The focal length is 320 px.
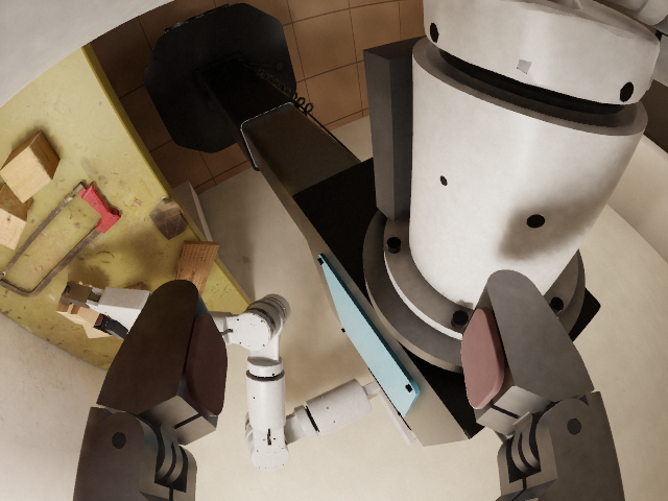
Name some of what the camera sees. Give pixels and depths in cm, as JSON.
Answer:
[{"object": "hacksaw", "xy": [92, 192], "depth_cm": 48.7}, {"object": "light wooden block", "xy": [19, 167], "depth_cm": 32.5}, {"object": "grey-brown sandpaper", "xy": [173, 227], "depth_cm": 67.3}, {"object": "brown ribbed wooden board", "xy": [189, 264], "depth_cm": 75.6}]

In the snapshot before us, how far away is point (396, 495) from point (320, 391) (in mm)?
383

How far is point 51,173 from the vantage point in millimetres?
382

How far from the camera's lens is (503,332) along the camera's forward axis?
0.085m

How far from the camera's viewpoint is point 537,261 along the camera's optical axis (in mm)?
130

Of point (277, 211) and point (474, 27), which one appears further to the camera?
point (277, 211)

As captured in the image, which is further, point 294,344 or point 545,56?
point 294,344

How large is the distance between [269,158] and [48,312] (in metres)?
0.734

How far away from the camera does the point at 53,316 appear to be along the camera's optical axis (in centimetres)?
61.5

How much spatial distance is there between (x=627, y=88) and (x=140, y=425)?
0.177 m

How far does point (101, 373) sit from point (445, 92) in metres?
1.209

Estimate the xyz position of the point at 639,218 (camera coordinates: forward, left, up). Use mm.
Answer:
(962, -1380, 144)

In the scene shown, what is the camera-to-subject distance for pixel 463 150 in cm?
10.9

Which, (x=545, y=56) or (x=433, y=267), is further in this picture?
(x=433, y=267)

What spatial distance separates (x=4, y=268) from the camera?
1.469 feet

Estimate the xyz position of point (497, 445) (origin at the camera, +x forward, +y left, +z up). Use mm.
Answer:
(701, -463, -551)

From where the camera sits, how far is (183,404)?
77 mm

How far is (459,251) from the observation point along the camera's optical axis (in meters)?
0.150
